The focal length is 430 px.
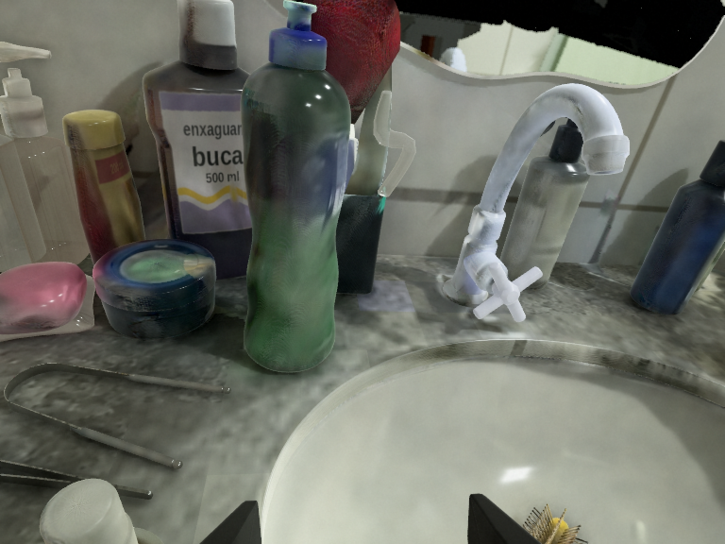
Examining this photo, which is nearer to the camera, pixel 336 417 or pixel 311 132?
pixel 311 132

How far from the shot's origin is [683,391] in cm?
34.7

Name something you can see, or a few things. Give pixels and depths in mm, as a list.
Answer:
- green bottle [281, 159]: 214 mm
- blue bottle [700, 213]: 356 mm
- white faucet handle [504, 288]: 324 mm

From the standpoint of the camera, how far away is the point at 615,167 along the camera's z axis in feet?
0.746

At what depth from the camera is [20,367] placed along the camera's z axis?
26.8cm

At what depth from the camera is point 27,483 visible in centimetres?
20.6

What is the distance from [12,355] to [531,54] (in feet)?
1.445

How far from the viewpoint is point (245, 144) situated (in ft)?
0.729

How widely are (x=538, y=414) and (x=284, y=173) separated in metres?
0.306

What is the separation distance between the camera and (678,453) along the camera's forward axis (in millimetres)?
352

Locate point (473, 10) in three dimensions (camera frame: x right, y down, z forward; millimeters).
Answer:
(86, -203, 334)

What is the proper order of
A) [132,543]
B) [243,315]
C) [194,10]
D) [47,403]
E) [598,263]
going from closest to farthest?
[132,543], [47,403], [194,10], [243,315], [598,263]

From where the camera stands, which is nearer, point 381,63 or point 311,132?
point 311,132

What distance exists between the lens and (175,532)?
7.76 inches

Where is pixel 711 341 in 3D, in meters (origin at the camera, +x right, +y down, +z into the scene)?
(0.307, 0.061, 0.378)

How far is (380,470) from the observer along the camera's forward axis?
333 millimetres

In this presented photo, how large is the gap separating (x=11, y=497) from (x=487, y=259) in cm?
32.7

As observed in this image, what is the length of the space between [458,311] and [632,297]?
18.9 centimetres
